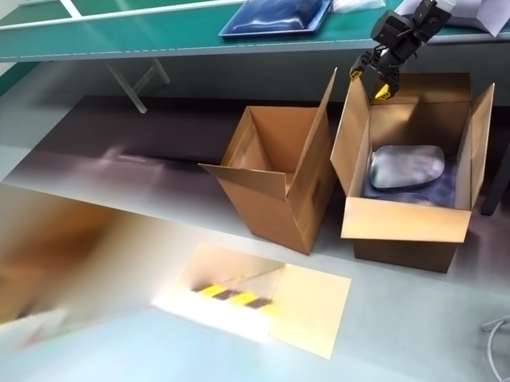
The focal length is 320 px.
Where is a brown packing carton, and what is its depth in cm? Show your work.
Position in the image: (450, 110)
Edge pixels: (390, 264), (423, 72)
Size in pixels = √((423 − 390)² + (264 − 72)²) = 195 px
Physical size ≈ 77.7 cm
Depth = focal length × physical size ÷ size in pixels = 320 × 77.7 ÷ 195 = 127.5 cm
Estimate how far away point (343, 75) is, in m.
2.302
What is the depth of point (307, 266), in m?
1.536
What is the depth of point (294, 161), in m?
1.796
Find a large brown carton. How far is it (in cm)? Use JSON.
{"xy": [296, 189], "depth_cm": 126.9}
